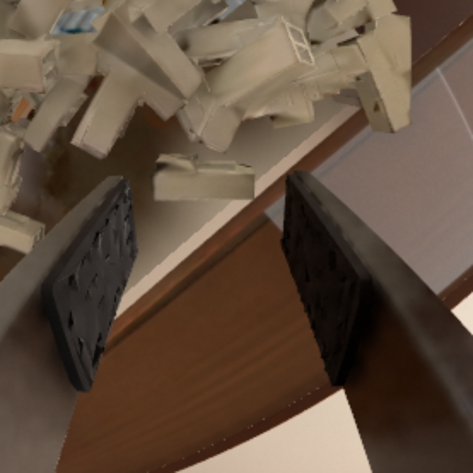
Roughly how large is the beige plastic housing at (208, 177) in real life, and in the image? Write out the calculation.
True size ~ 2.8 cm
Edges: (150, 177), (254, 177)
Size in the image = 254 - 150 = 104 px
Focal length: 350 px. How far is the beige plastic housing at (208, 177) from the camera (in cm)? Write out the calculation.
Distance = focal length * true size / size in the image = 350 * 2.8 / 104 = 9.4 cm
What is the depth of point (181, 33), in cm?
7.6
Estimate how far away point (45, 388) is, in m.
0.04
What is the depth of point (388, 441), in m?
0.04
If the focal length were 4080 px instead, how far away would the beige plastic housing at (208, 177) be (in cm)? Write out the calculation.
Distance = focal length * true size / size in the image = 4080 * 2.8 / 104 = 109.8 cm
